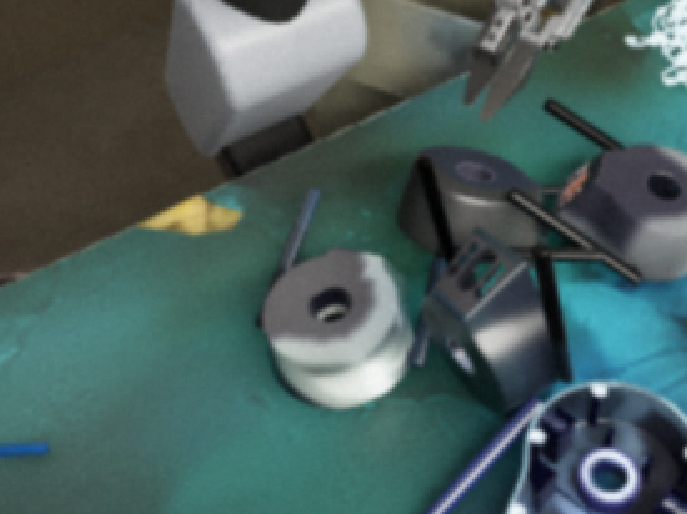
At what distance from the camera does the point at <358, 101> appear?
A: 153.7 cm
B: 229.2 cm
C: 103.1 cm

A

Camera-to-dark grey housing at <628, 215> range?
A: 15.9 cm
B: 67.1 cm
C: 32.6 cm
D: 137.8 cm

B

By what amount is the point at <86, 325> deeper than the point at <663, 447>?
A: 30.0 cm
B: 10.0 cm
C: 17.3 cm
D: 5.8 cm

C

